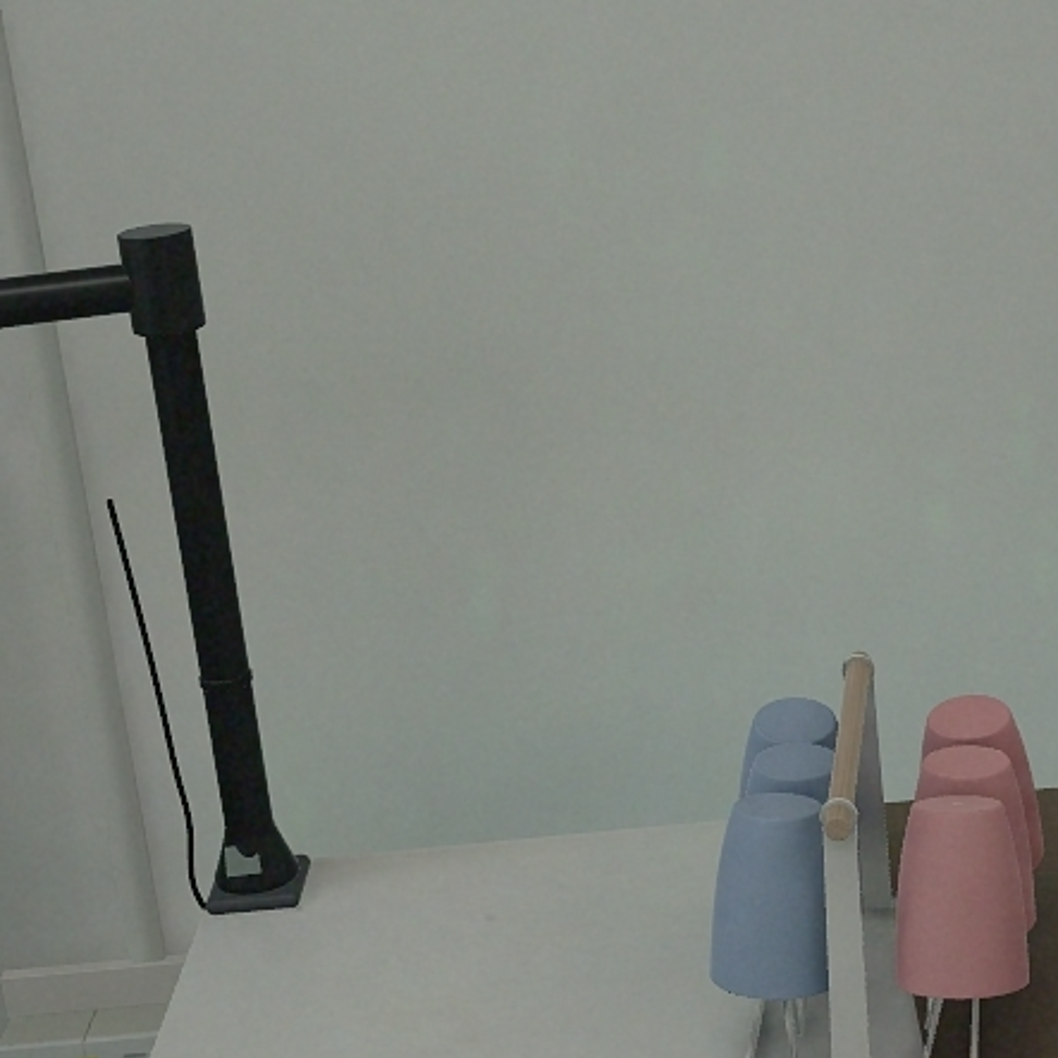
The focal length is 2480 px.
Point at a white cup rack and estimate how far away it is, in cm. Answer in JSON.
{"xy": [851, 825], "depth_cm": 139.0}
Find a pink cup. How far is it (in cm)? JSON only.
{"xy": [973, 884], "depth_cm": 140.4}
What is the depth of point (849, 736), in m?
1.475
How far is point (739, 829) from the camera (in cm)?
142.9
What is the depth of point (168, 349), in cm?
161.5
